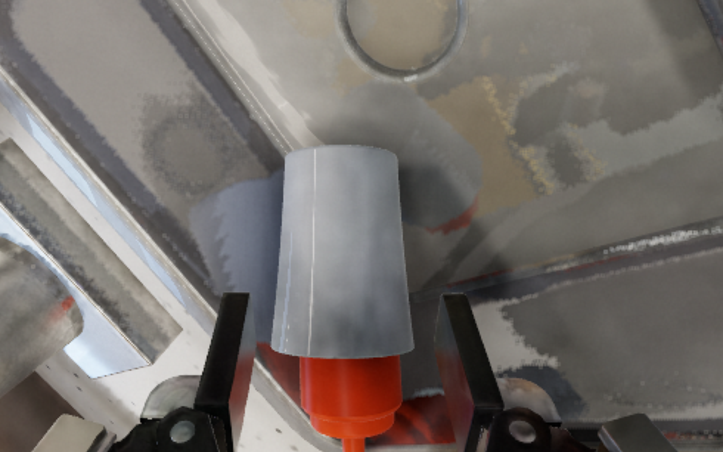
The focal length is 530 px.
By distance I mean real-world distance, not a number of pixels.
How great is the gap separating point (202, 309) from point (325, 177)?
0.201 ft

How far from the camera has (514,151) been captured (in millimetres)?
176

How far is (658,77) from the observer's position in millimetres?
147

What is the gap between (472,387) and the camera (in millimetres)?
115

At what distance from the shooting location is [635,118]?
156mm

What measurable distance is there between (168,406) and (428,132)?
12.0 centimetres

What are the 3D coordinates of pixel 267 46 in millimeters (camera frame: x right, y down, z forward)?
(-34, -64, 187)

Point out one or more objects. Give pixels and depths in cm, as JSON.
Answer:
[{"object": "grey cup", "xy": [340, 276], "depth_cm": 16.1}]

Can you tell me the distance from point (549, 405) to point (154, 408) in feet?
0.27

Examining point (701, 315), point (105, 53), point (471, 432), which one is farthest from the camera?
point (105, 53)

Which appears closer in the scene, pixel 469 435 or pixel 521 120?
pixel 469 435

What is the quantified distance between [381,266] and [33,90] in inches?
4.59

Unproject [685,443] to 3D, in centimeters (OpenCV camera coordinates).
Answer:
(7.4, 5.0, 12.8)

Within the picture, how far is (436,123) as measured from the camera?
180 millimetres

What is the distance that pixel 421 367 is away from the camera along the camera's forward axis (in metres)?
0.20

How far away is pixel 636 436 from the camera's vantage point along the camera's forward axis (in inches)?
3.91

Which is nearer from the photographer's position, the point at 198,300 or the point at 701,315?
the point at 701,315

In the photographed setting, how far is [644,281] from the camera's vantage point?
167mm
